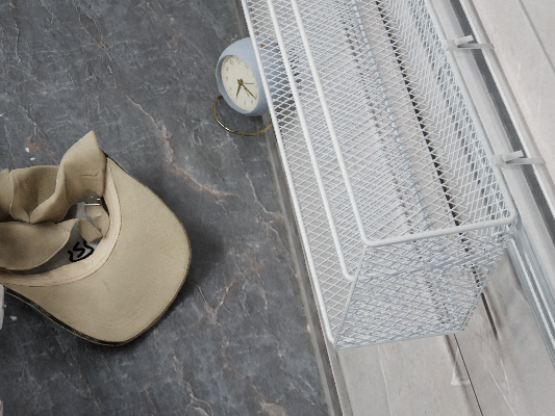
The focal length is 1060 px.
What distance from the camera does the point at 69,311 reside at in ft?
3.328

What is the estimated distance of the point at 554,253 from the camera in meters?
0.641

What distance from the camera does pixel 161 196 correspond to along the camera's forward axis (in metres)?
1.159

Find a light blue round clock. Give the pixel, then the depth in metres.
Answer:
(234, 62), 1.183 metres

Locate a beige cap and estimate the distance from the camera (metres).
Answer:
(128, 251), 1.071 metres

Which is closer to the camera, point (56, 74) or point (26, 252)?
point (26, 252)

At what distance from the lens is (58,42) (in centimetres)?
127.9

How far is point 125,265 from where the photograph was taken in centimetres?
106.6

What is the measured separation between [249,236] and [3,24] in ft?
1.361

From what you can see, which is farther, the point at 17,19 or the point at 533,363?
the point at 17,19

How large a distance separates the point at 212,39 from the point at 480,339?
0.657 m

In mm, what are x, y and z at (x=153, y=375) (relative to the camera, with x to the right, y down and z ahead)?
(-119, 162, 1023)

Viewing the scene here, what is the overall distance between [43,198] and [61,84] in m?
0.196

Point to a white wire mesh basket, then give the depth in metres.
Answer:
(361, 278), 0.674 metres

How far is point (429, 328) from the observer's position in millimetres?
751

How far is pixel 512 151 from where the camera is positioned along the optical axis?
0.689 m

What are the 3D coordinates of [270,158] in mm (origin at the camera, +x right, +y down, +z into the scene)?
(-8, -57, 1220)

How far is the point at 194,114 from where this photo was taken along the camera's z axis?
124.2 cm

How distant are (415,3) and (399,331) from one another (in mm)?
242

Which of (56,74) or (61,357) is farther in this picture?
(56,74)
